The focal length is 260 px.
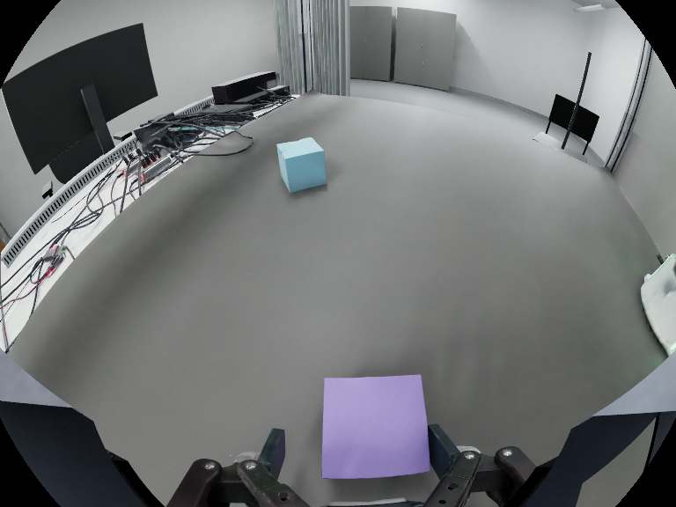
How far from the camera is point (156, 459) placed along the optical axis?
13.2 cm

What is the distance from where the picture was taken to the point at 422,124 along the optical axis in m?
0.61

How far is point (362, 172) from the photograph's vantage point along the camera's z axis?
42.0cm

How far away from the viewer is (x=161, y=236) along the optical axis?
324 mm

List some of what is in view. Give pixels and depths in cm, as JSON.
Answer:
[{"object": "black box", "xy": [246, 83], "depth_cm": 74.3}, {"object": "blue block", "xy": [301, 170], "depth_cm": 36.2}, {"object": "purple block", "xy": [371, 440], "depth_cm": 11.7}]

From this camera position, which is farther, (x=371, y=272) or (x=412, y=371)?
(x=371, y=272)

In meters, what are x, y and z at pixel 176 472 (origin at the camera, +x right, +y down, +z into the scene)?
(-0.134, 0.181, 0.129)

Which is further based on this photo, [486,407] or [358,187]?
[358,187]

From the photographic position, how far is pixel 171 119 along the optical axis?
55.1 centimetres

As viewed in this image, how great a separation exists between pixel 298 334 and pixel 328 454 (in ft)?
0.41

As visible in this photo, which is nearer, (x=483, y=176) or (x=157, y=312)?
(x=157, y=312)

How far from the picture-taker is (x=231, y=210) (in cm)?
35.6

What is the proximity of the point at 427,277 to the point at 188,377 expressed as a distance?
0.855 feet

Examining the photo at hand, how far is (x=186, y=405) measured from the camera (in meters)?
0.17

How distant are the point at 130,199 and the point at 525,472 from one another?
2.194 feet

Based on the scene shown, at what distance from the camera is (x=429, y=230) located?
1.047 feet

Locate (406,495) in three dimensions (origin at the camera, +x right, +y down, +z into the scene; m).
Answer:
(0.050, 0.178, 0.127)

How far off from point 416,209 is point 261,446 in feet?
1.09
